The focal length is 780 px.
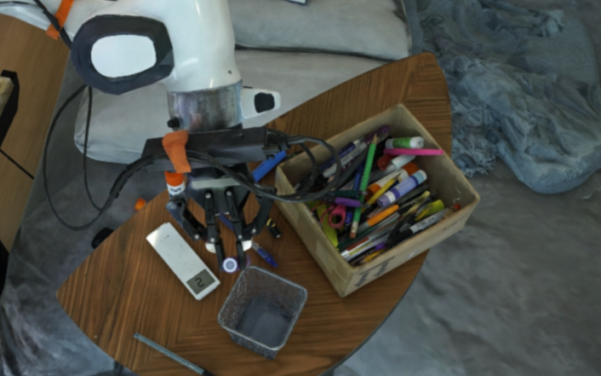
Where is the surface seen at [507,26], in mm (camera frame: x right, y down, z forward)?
(536, -418, 2015)

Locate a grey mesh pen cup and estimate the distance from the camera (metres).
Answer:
[256,321], 1.149 metres

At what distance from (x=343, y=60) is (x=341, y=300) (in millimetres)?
763

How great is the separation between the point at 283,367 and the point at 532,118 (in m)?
0.964

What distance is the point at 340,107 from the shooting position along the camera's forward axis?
1.340 meters

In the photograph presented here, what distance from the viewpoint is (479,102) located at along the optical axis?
1839 mm

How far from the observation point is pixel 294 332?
1147 millimetres

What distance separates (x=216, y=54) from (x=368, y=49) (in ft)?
3.272

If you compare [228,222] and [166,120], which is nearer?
[228,222]

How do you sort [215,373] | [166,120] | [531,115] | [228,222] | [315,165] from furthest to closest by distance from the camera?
[531,115] > [166,120] > [228,222] > [215,373] > [315,165]

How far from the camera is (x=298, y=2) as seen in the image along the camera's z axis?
1.745 m

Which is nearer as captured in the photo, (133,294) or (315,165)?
(315,165)

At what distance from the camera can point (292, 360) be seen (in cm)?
112.7

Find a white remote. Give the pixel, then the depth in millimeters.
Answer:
(185, 270), 1165 millimeters

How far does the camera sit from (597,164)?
1798 mm

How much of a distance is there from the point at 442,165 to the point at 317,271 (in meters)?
0.251

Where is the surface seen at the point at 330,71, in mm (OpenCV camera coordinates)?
(68, -261, 1739)

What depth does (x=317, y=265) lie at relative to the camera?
1.199 metres

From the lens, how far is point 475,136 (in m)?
1.813
